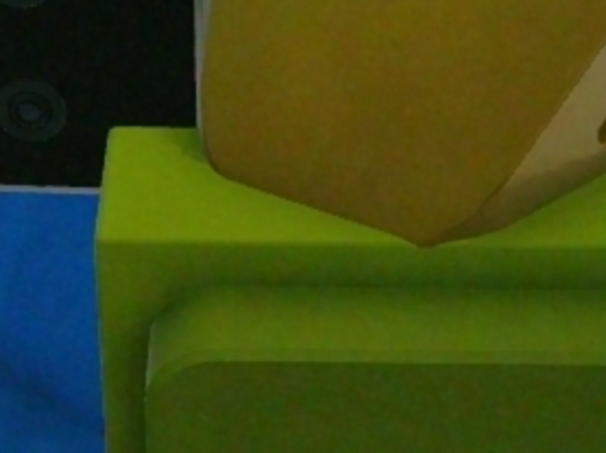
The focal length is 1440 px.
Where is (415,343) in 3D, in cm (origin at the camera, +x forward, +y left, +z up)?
(6.4, -0.5, -0.5)

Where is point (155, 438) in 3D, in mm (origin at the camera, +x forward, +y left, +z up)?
(65, 7, -10)

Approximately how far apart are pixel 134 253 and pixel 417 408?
1.4 centimetres

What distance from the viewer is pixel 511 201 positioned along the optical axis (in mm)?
66

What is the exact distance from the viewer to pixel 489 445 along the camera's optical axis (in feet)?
0.217

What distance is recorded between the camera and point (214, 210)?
0.067 metres

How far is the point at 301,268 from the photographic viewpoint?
0.066 meters

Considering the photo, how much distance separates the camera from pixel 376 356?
63 millimetres

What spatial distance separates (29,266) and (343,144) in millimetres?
299

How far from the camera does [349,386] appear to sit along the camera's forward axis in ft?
0.209

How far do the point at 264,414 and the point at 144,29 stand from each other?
10.4 cm

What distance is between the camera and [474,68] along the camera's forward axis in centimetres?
6.6

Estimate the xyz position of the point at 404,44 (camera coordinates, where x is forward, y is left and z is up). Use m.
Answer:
(0.067, -0.005, 0.009)

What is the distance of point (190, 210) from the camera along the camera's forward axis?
2.62 inches

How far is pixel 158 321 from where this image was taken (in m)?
0.066
